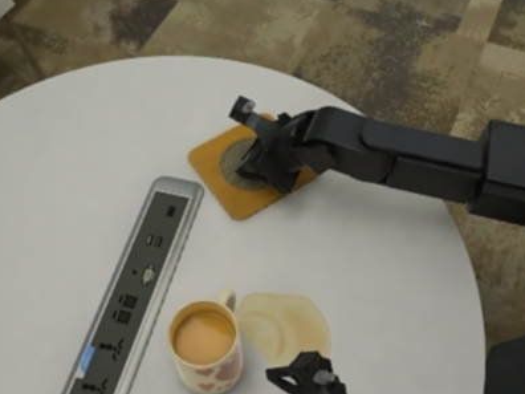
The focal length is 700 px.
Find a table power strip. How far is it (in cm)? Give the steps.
Location: (166, 222)
Edges: (103, 296), (156, 319)
Apparent size = sqrt((156 - 103)**2 + (319 - 296)**2) = 58 px
True size ~ 8.0 cm
Distance from the camera = focal length * true size / apparent size = 700 * 8.0 / 58 = 96.6 cm
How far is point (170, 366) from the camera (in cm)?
86.9
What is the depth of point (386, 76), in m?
2.11
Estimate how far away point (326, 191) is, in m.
1.01
